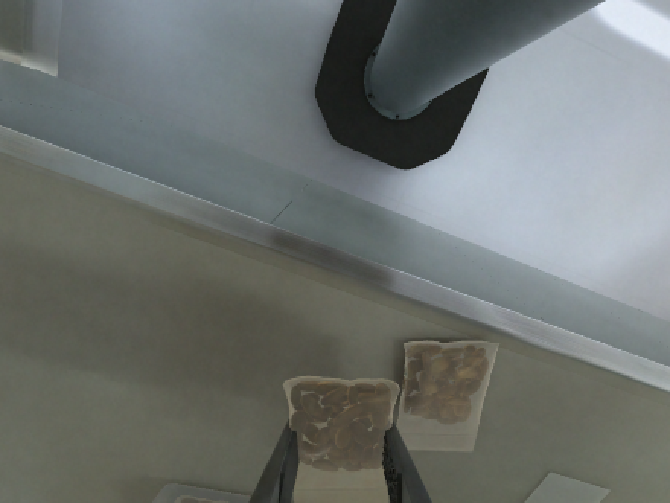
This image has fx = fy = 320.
I need the distance between the fingertips and the flat white rectangle at pixel (571, 500).
Answer: About 23.0cm.
